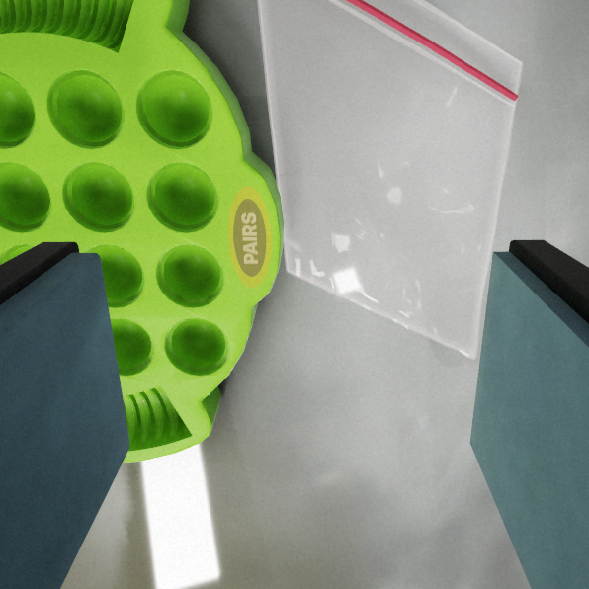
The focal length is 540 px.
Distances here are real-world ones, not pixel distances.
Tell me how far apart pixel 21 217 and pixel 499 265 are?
0.438 ft

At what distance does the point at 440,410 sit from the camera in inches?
7.13

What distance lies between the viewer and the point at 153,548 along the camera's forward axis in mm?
209

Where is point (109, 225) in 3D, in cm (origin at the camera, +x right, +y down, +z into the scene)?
(-4.9, -1.8, 14.7)

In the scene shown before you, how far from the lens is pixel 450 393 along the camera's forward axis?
17.8 centimetres

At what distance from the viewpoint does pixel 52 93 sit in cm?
13.4

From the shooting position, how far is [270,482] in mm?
195

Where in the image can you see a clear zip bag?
(385, 152)

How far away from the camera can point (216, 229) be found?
0.469 feet

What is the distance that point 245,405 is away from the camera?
0.183 m

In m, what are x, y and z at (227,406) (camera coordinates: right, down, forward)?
(-0.022, 0.038, 0.183)

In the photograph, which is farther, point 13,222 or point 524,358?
point 13,222

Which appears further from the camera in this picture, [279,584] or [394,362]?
[279,584]

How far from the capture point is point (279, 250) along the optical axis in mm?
145

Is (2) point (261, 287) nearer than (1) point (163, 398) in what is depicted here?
Yes

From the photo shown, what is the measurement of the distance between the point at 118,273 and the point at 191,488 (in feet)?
0.281

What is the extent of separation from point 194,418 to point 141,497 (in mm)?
55

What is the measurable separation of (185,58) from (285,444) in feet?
0.412
